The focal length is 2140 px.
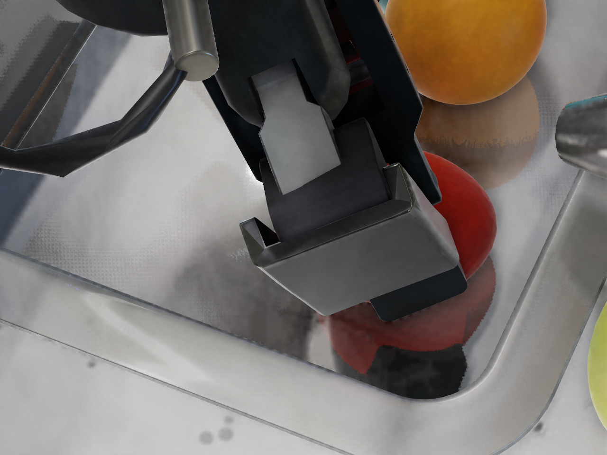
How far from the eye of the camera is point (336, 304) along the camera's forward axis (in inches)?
17.82

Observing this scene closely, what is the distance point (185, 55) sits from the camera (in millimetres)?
339

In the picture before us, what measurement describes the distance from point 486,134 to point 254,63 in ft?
0.502

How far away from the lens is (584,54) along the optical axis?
1.838 ft

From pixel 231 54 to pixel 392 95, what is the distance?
5.3 cm

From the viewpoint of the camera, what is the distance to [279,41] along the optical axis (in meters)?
0.404

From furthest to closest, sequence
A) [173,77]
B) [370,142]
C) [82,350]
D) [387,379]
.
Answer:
[387,379], [82,350], [370,142], [173,77]

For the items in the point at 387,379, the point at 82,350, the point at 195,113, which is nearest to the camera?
the point at 82,350

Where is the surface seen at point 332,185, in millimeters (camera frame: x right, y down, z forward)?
(5, -8, 404)

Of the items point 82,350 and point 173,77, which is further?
point 82,350

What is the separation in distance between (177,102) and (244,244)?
0.158 ft

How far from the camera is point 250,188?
542 millimetres

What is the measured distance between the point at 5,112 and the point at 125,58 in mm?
38

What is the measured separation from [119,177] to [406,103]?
0.393 feet

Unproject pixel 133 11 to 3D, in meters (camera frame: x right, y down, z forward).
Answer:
(-0.031, -0.040, 0.396)

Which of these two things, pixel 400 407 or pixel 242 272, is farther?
pixel 242 272

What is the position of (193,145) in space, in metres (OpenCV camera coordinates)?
(-0.028, -0.021, 0.550)

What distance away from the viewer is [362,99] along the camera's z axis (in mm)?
455

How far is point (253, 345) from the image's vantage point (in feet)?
1.433

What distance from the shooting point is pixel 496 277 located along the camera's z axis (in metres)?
0.524

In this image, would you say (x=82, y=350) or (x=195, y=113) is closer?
(x=82, y=350)

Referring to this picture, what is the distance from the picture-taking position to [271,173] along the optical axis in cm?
41.2

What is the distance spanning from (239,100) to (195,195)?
0.436ft
